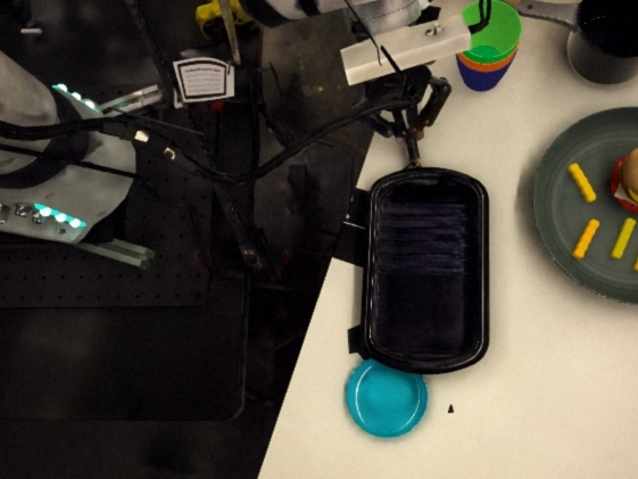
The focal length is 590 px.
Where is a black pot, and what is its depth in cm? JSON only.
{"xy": [615, 8], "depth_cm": 78.7}
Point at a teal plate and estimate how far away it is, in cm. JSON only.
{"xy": [400, 401], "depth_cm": 71.5}
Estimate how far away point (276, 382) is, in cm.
149.8
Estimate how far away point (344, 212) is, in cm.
151.1
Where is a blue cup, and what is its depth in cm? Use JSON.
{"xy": [469, 77], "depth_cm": 75.6}
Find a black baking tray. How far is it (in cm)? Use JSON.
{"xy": [447, 253], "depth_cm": 75.1}
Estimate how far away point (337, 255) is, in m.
0.77
